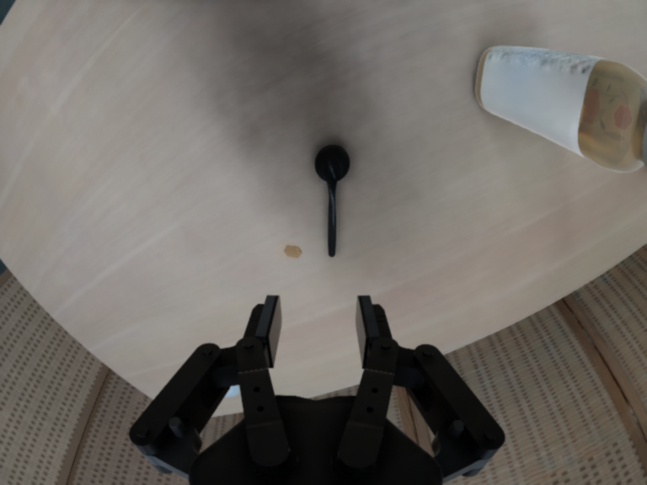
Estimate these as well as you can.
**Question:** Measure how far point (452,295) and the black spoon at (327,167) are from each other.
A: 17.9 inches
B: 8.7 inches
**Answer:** B

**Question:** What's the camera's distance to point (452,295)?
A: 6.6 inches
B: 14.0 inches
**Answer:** B

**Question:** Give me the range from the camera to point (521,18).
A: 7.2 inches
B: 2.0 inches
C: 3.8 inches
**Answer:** A

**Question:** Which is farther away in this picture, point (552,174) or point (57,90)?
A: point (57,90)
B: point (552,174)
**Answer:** B

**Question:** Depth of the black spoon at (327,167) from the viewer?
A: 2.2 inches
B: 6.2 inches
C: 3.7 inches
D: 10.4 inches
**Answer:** D

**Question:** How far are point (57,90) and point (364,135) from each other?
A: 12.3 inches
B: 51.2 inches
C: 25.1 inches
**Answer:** A

